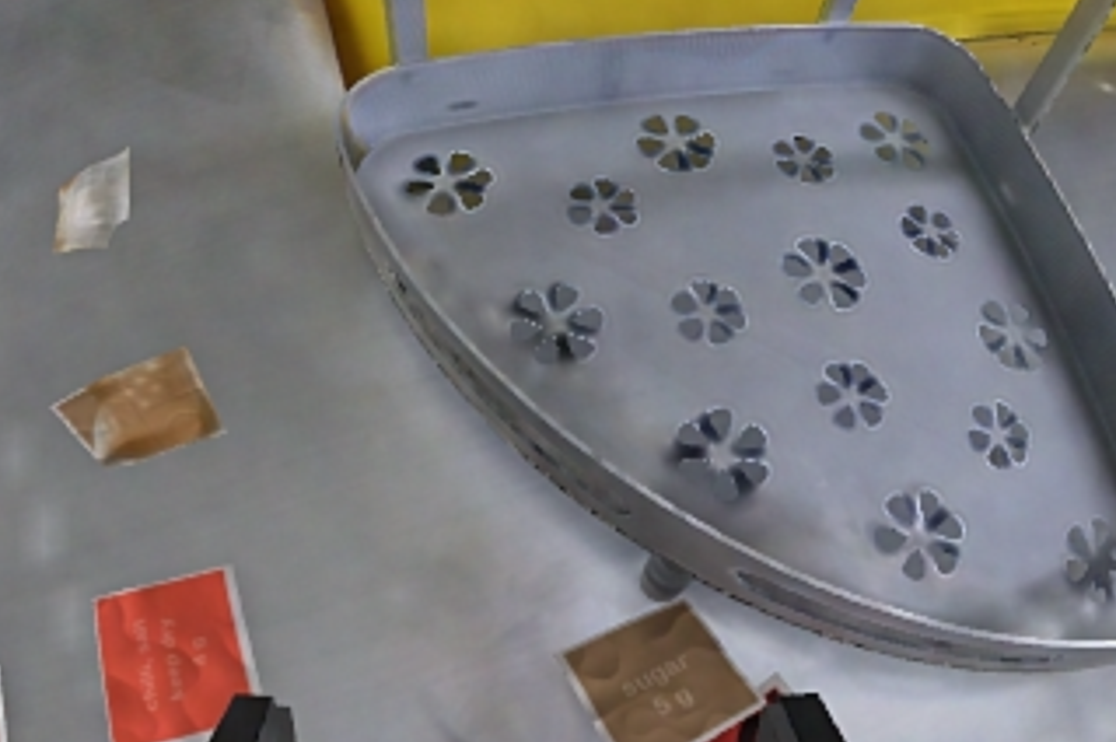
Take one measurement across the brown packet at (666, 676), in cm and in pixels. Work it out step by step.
Real size ≈ 4.4 cm
Edge pixels: (591, 721), (720, 644)
Size in pixels = √((720 − 591)² + (721 − 644)²) = 150 px
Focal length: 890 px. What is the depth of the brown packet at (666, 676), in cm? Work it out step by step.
Distance = focal length × real size ÷ size in pixels = 890 × 4.4 ÷ 150 = 26.1 cm
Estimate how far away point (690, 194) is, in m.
0.282
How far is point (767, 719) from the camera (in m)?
0.130
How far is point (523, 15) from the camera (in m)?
0.313
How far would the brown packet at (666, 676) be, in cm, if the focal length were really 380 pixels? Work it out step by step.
Distance = focal length × real size ÷ size in pixels = 380 × 4.4 ÷ 150 = 11.1 cm
